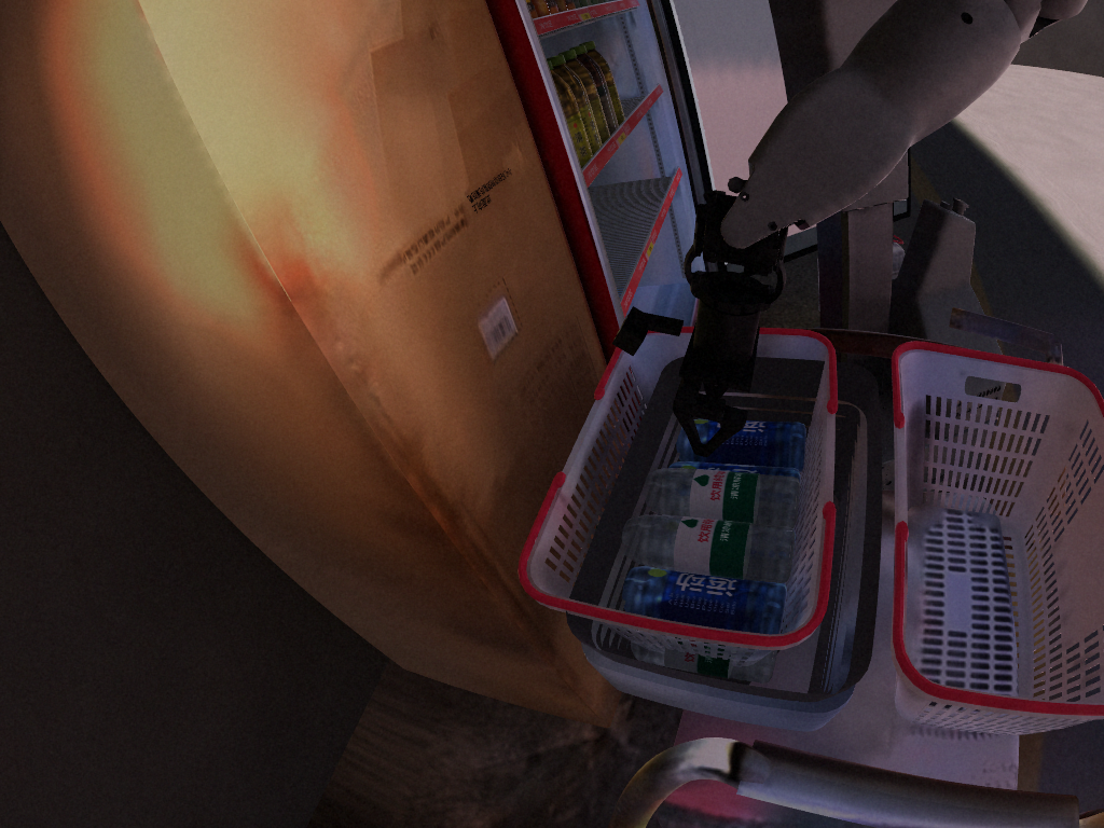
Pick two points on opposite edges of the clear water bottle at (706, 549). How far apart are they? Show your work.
Real size ≈ 6.1 cm
Endpoints: (704, 574), (710, 518)
Size in the image = sqrt((710 - 704)^2 + (574 - 518)^2) = 56 px
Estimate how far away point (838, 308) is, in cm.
98.2
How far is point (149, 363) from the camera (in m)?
0.516
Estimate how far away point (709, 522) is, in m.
0.561
